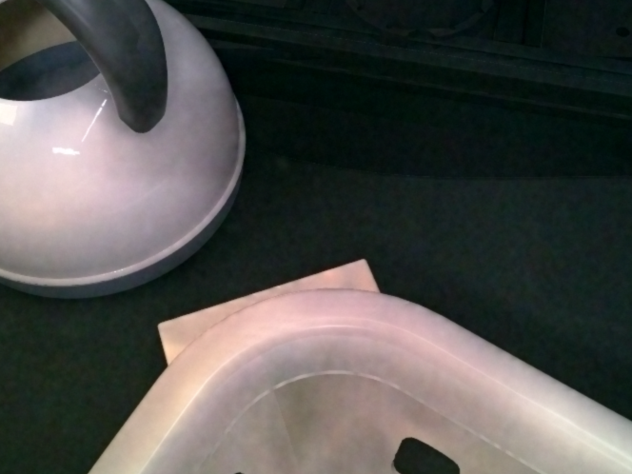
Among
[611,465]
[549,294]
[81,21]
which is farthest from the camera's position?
[549,294]

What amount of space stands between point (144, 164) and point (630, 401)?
183 mm

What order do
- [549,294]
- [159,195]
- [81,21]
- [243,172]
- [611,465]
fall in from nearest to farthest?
[611,465] → [81,21] → [159,195] → [549,294] → [243,172]

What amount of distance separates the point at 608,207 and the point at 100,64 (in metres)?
0.199

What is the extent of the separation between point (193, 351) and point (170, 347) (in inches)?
3.43

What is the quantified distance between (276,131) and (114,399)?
0.129m

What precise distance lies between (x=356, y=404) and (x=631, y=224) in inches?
6.93

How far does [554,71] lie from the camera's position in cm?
31.3

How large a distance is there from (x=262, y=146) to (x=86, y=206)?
0.094 meters

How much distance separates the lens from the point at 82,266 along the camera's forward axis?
0.257m

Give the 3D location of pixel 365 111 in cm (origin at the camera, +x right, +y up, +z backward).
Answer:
(2.2, 5.4, -32.2)

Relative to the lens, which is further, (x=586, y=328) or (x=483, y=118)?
(x=483, y=118)

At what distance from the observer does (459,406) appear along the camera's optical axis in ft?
0.466

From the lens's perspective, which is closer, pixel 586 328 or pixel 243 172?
pixel 586 328

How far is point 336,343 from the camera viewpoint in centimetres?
14.5

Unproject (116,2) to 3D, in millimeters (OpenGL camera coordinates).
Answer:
(-55, 65, -207)

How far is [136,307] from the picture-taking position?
27.4cm

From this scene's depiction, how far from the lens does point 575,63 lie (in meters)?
0.308

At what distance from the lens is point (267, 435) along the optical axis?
0.531 ft

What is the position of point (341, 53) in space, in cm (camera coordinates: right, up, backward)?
(1.1, 7.8, -31.5)

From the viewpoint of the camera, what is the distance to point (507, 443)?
141 millimetres

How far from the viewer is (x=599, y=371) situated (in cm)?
25.9

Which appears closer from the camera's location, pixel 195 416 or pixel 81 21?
pixel 195 416
